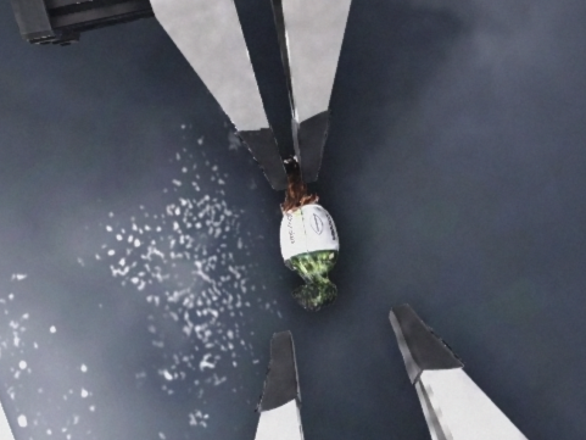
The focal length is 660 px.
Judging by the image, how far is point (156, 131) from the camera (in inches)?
11.34

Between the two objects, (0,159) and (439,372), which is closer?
(439,372)

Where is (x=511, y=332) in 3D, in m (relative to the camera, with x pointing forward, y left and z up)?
(0.261, -0.087, -0.045)

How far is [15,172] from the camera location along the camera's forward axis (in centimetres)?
28.4

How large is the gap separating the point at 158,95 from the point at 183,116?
1.5 centimetres

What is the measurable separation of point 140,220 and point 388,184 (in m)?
0.104

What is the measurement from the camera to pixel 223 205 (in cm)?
27.8

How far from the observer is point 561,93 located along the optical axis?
289mm

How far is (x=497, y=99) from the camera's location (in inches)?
11.38

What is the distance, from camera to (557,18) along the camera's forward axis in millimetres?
300

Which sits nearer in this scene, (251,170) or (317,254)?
(317,254)

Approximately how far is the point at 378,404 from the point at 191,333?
78 mm

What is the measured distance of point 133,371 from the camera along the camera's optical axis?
260 mm

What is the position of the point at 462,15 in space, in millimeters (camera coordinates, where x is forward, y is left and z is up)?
(301, -77, 93)

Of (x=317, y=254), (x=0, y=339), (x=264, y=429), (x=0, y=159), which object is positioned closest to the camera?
(x=264, y=429)

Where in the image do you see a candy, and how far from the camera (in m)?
[314,287], 0.242 m

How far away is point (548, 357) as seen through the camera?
0.846ft

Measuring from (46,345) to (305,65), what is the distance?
148 mm
